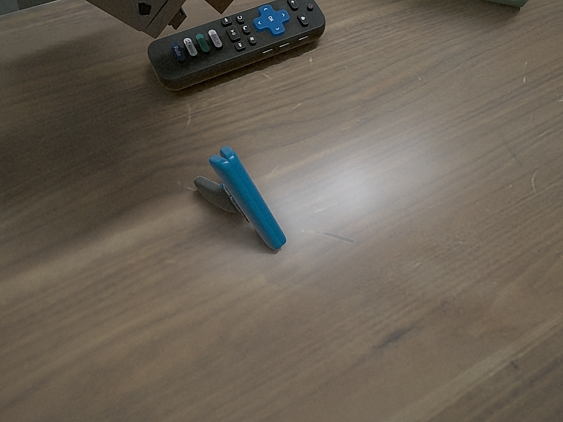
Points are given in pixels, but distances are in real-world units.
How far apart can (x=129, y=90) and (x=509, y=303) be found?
31.7cm

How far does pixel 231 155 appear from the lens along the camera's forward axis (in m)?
0.133

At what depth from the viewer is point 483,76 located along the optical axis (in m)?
0.242

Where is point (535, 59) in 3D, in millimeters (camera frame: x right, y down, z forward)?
(227, -135, 251)

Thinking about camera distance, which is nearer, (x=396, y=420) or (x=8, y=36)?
(x=396, y=420)

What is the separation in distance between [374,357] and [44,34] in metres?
0.347

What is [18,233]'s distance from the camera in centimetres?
18.6

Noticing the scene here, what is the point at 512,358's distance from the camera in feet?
0.604

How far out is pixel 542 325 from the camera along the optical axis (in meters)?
0.191

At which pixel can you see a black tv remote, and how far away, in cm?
(183, 50), 20.9 cm

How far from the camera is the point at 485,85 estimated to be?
0.787ft

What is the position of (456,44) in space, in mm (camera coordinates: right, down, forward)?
(155, -147, 250)

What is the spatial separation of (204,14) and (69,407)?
29.8cm

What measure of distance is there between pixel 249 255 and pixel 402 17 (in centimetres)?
25.2

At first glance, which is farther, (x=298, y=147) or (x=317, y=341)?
(x=298, y=147)

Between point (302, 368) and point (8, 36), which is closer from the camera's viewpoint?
point (302, 368)

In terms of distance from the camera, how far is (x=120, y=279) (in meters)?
0.182

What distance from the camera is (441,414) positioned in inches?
6.82
